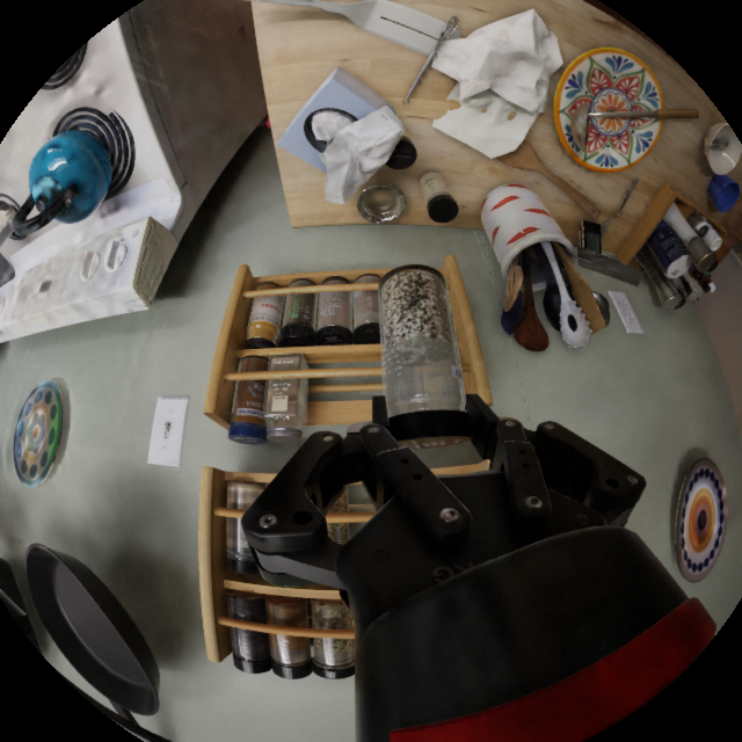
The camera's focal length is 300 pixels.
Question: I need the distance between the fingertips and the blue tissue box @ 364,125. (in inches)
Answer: 12.9 inches.

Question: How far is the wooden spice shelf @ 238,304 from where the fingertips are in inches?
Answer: 12.3 inches.

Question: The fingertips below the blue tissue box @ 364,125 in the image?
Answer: Yes.

